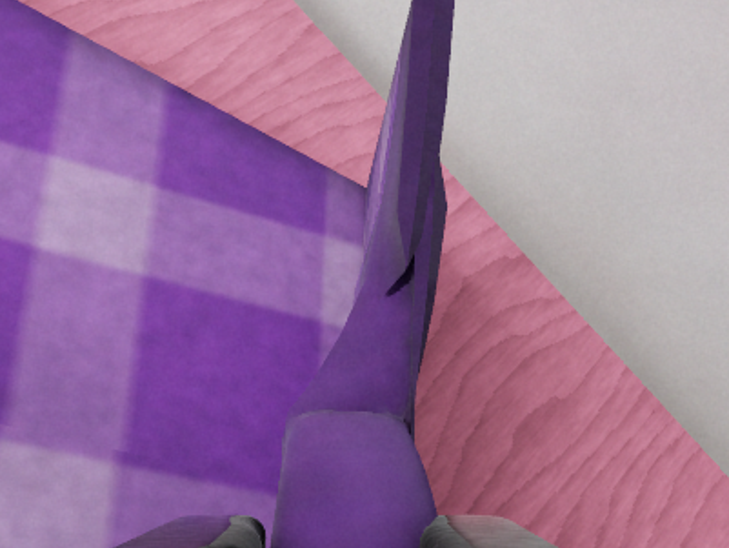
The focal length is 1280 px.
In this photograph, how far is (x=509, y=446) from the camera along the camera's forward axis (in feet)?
0.635

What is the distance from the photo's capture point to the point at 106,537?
0.152 m

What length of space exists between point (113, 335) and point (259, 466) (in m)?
0.025

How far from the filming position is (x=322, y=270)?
0.185 meters

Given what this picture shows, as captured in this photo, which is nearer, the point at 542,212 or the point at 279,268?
the point at 279,268

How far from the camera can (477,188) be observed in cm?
24.8

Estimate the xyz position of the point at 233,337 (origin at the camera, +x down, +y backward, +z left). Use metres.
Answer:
(0.009, -0.173, 0.018)

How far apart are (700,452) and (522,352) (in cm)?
3.7

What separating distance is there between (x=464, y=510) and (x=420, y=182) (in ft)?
0.263

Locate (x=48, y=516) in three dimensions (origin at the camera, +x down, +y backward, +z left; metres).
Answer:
(0.028, -0.150, 0.037)

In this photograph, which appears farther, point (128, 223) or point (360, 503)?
point (128, 223)

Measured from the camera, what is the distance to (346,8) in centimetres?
23.9

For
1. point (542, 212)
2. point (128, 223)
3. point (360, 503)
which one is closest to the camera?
point (360, 503)

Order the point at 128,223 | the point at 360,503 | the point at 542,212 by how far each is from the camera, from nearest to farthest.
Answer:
the point at 360,503
the point at 128,223
the point at 542,212

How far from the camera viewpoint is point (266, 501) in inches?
6.48

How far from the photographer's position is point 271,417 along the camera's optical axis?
0.170 metres

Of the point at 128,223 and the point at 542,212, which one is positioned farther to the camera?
the point at 542,212

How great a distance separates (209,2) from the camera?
204 mm

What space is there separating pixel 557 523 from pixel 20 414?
3.22 inches

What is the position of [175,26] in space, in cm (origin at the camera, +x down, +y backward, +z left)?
(-3.8, -19.9, 2.9)

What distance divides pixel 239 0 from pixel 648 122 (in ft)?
0.235

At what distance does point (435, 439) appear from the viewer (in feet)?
0.615

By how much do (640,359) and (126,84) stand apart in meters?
0.120
